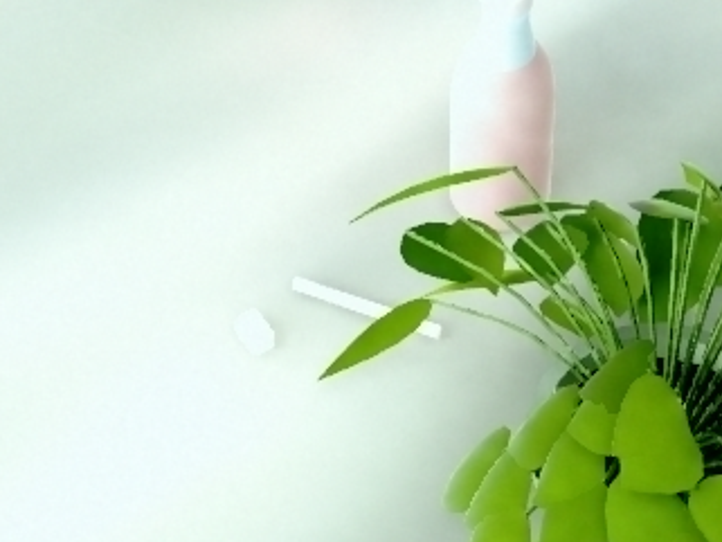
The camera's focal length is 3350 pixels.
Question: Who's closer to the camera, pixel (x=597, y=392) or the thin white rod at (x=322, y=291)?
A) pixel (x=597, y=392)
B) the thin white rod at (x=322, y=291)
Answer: A) pixel (x=597, y=392)

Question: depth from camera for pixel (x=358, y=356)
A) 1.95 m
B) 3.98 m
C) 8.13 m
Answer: A) 1.95 m

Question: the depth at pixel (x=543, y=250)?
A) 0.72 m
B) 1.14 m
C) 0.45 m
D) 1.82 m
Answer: D) 1.82 m

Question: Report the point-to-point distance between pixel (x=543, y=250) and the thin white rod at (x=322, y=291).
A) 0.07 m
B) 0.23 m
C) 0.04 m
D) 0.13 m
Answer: B) 0.23 m

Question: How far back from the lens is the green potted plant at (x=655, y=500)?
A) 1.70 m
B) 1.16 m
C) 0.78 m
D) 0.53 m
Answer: A) 1.70 m

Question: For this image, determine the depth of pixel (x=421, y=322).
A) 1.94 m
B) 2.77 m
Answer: A) 1.94 m

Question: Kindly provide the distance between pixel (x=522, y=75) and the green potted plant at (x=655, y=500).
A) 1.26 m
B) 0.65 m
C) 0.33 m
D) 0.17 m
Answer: C) 0.33 m

